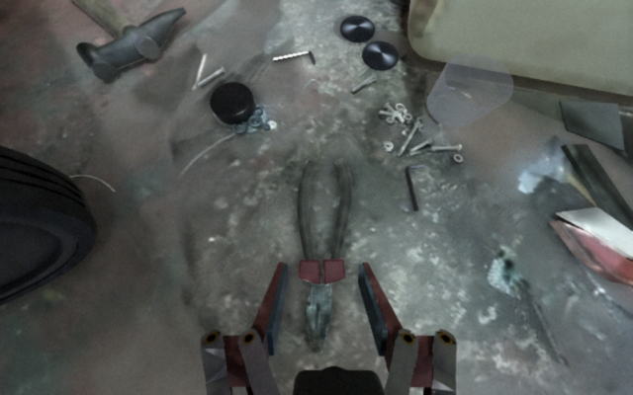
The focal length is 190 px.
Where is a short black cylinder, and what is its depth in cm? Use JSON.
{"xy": [227, 96], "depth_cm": 21.3}
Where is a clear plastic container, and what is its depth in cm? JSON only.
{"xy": [448, 104], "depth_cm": 19.7}
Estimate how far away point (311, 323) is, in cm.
16.1
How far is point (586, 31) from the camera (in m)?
0.177
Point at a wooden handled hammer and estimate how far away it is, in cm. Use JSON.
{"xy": [153, 29], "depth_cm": 23.1}
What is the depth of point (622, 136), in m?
0.220
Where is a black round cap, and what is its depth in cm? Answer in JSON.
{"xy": [372, 58], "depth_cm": 24.3}
